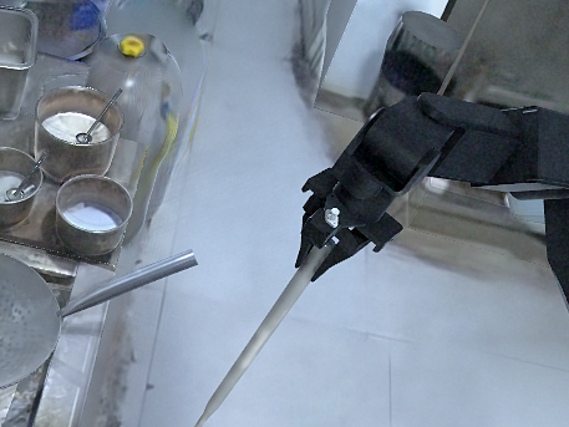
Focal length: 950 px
Check: the surface at x=28, y=370 nearer than 3 metres to camera? Answer: Yes
So which is further, the surface at x=173, y=356 or the surface at x=298, y=294? Answer: The surface at x=173, y=356 is the farther one.
Where along the depth axis is the surface at x=222, y=197, counting from the camera, in m? Answer: Maybe 2.97 metres.
From this vantage point, how far off is the surface at x=334, y=199, in m? Answer: Its depth is about 0.96 metres.
Compute the norm of the vector from the surface at x=334, y=199 to the surface at x=28, y=370. Use m. Answer: The distance is about 0.73 metres.
